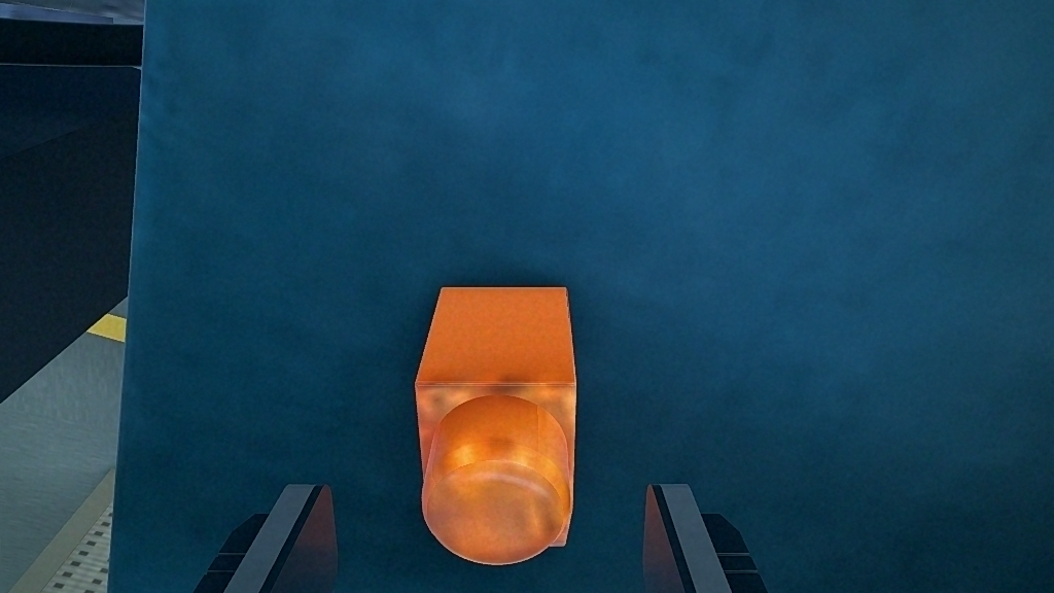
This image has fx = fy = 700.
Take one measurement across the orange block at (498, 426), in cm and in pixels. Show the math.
Actual size: about 2.9 cm
Endpoints: (419, 426), (575, 426)
Size in pixels = 575 - 419 = 156 px
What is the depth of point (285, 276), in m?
0.16
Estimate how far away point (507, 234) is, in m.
0.16
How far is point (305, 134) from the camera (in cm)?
14.9
